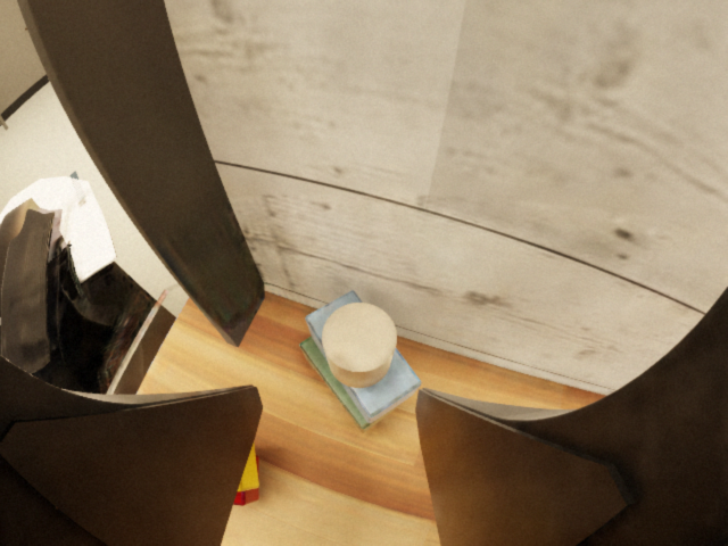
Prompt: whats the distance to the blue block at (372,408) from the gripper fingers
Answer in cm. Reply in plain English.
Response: 4.0 cm away.

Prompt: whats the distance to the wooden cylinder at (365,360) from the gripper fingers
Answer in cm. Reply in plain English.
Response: 2.1 cm away.

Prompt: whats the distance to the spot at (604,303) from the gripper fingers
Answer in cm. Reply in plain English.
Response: 11.7 cm away.

